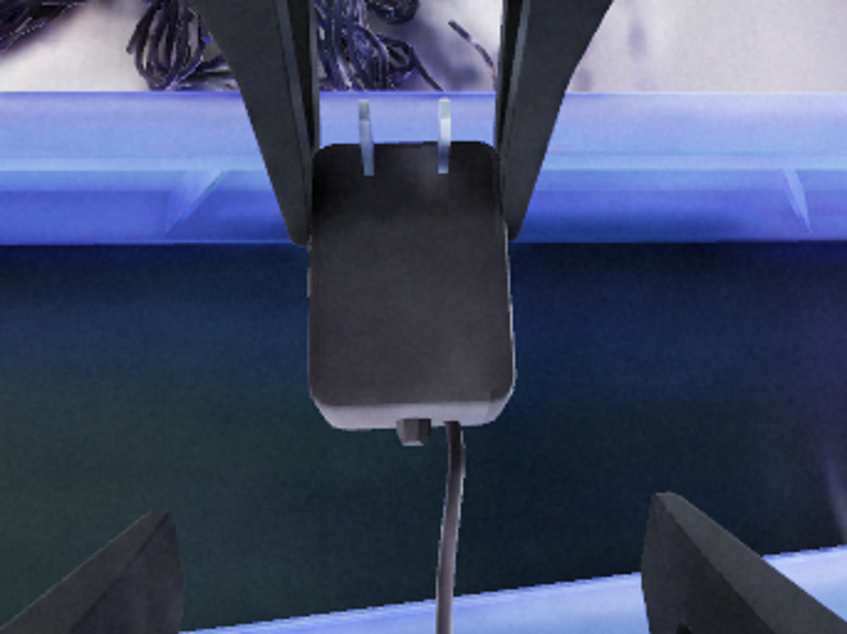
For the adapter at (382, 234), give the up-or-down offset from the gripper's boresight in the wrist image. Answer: 0.018 m up
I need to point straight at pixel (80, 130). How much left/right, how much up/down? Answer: 0.092 m left; 0.004 m up
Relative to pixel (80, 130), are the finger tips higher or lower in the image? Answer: Lower
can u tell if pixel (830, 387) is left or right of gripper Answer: Right
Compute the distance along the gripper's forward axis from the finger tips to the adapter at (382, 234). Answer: 0.053 m
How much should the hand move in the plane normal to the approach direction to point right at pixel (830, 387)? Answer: 0.147 m right; 0.102 m down
